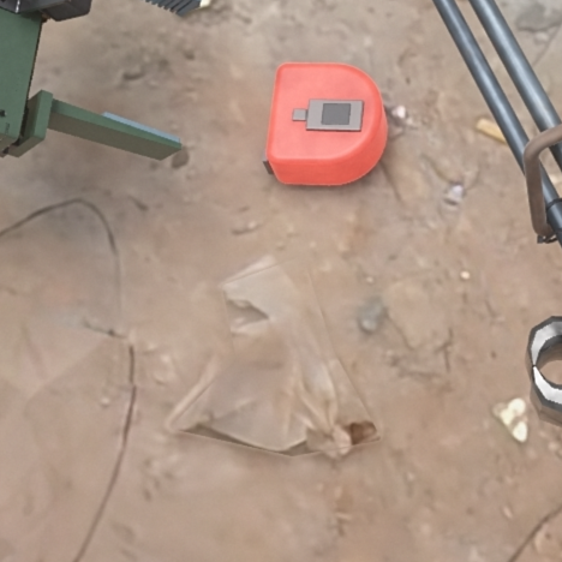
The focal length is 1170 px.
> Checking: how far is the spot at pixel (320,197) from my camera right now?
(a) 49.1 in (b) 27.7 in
(b) 27.7 in
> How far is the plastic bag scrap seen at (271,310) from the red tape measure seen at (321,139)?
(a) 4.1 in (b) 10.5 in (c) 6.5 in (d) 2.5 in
(a) 4.1 in
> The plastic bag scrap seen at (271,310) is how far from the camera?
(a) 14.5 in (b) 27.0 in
(b) 27.0 in
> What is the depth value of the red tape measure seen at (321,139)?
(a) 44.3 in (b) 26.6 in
(b) 26.6 in
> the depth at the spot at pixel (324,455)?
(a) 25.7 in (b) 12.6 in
(a) 25.7 in
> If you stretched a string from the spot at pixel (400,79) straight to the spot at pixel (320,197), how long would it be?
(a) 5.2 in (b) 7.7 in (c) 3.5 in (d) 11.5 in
(c) 3.5 in
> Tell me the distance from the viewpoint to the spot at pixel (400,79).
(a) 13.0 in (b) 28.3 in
(b) 28.3 in
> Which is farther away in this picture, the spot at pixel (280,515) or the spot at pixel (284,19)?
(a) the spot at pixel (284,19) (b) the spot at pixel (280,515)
(a) the spot at pixel (284,19)
